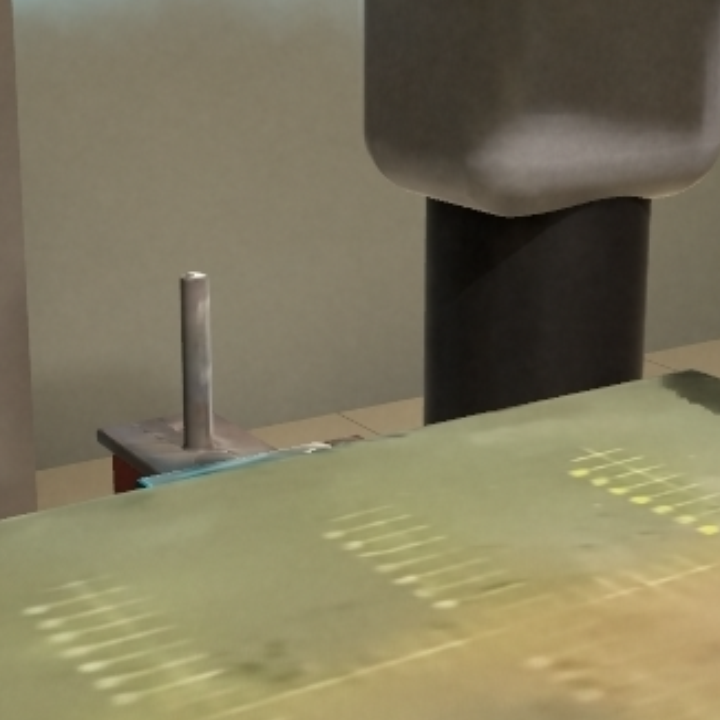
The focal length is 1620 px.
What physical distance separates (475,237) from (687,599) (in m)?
0.475

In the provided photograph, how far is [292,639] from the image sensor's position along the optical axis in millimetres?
430

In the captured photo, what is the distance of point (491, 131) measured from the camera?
0.846 m

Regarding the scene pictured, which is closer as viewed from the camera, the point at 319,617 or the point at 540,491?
the point at 319,617

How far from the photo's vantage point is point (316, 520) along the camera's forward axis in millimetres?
508

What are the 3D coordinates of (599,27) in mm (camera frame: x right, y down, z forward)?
(125, -173, 848)

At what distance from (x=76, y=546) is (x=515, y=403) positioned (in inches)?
18.55

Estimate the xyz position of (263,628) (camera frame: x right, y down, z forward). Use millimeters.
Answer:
(-26, 71, 436)

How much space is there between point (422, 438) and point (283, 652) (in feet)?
0.563

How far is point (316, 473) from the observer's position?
1.796 feet

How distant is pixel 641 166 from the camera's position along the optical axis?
89.0 centimetres

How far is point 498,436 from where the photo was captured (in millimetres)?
584

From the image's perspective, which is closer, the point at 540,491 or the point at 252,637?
the point at 252,637

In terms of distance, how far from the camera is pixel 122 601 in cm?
45.1

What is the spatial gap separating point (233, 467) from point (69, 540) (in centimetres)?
9.1

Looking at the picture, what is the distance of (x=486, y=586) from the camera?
1.516 ft

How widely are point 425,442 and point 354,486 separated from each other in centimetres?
5.0

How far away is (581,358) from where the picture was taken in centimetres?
91.9

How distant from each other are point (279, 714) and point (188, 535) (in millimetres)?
114

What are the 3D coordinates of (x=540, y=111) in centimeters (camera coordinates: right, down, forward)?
(9.3, -12.9, 84.2)
